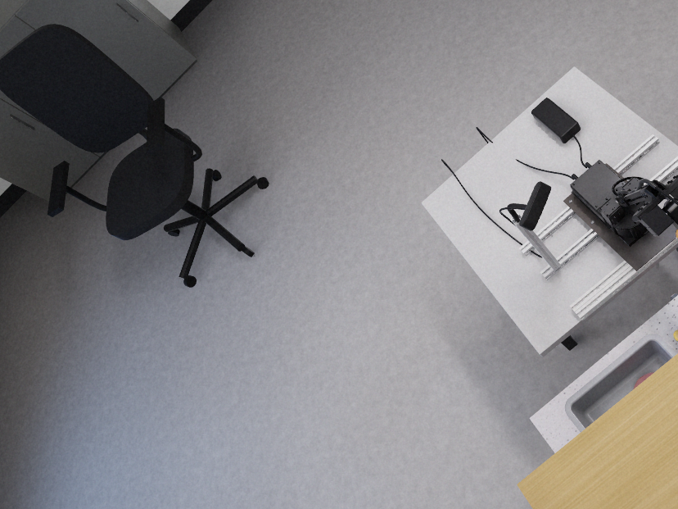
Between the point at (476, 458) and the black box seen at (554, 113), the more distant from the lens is the point at (476, 458).
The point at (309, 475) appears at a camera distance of 2.43 metres.
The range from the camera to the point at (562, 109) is 1.58 metres.
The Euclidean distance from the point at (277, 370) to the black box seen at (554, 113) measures 1.61 metres.
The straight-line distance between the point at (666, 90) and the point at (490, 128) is 0.67 metres.
